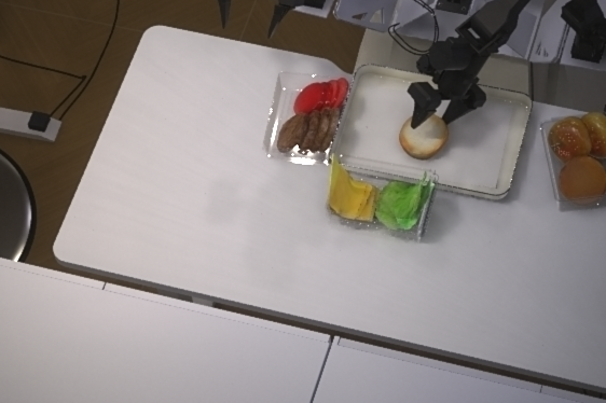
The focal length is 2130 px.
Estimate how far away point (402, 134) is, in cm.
424.5
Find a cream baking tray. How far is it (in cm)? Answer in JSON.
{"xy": [520, 108], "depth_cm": 428.7}
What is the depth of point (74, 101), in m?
5.413
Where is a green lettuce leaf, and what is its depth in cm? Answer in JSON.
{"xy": [411, 200], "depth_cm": 411.5}
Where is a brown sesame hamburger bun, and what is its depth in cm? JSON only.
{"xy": [567, 129], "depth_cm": 416.4}
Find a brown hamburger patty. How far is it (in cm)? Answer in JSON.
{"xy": [324, 129], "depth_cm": 419.2}
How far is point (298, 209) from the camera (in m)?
4.192
